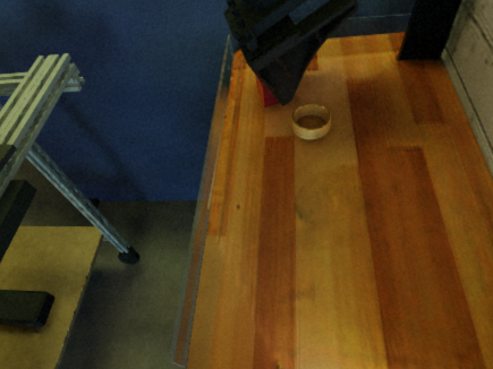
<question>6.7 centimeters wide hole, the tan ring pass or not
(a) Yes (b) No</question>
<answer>a</answer>
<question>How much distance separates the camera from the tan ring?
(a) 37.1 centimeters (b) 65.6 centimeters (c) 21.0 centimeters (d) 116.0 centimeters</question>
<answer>a</answer>
